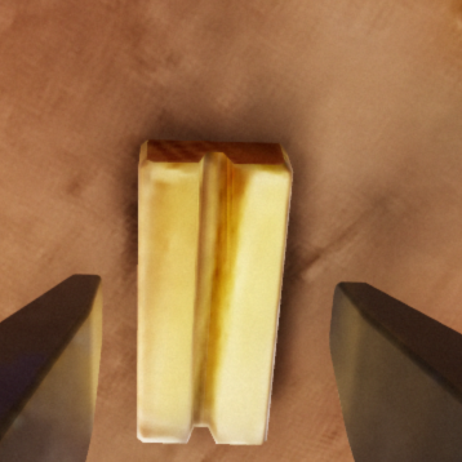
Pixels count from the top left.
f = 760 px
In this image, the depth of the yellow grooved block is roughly four inches.
